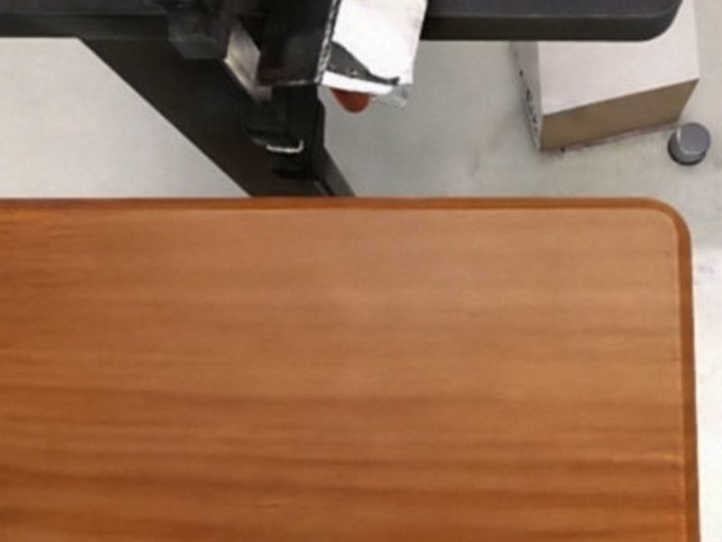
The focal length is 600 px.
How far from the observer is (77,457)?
21.7cm

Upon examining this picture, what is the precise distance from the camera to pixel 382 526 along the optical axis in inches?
7.37

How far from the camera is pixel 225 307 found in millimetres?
219

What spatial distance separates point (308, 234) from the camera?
0.219 meters

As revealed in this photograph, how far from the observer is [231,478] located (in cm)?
20.3

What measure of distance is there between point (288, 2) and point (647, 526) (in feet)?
0.768

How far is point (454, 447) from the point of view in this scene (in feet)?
0.618

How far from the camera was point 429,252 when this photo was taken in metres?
0.208

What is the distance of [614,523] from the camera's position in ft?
0.557

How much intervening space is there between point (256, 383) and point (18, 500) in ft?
0.280

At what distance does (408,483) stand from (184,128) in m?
0.453

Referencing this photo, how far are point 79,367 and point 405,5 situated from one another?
0.176 metres

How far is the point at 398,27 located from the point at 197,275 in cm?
12.0

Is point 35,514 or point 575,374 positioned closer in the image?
point 575,374

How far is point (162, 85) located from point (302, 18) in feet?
0.931

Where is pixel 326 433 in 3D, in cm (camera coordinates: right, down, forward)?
(-0.9, 5.5, 20.0)

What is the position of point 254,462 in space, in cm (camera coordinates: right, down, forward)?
(-3.2, 6.5, 20.3)

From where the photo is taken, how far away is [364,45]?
247 millimetres

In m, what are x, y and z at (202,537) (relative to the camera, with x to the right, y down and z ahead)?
(-0.049, 0.089, 0.200)
